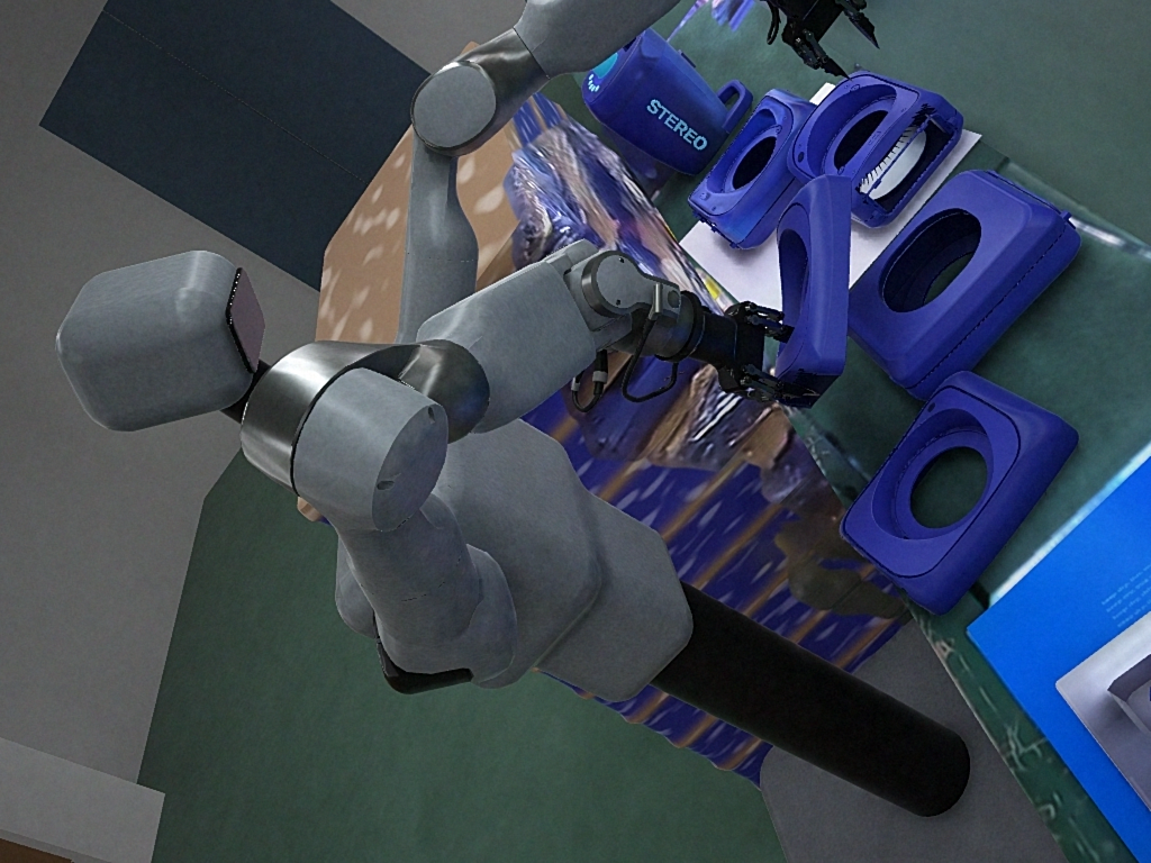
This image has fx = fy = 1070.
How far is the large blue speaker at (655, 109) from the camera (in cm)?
183.9
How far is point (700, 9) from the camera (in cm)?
230.6
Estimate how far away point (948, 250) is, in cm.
120.3
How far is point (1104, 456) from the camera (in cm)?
94.7
